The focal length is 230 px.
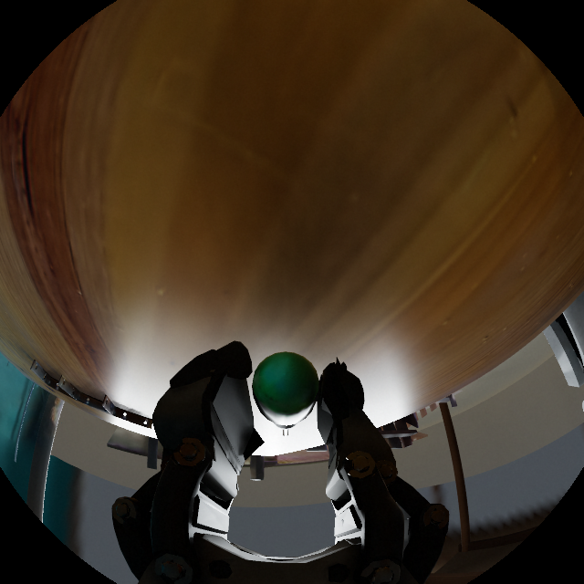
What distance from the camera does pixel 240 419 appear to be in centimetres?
7.9

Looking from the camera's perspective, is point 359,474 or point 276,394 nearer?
point 359,474

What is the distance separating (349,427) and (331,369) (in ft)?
0.094

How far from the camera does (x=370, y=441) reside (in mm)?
65

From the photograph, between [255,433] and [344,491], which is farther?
[255,433]

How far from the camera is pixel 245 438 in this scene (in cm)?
8.6

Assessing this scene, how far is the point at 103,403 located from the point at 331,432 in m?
0.266

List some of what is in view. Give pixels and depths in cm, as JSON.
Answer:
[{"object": "angle bracket", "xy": [113, 411], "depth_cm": 22.5}]

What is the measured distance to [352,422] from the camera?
0.235ft

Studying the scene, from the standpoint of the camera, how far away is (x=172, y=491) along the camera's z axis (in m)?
0.035

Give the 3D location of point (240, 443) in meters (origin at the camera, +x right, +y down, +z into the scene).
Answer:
(-0.021, 0.062, 0.081)

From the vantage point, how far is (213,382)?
63 millimetres

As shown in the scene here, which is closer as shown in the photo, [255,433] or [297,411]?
[297,411]

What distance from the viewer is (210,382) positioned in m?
0.062

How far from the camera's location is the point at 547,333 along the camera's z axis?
7.76 inches

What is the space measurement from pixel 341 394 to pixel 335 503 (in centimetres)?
4.4

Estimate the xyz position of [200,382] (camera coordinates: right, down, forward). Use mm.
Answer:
(-27, 27, 62)
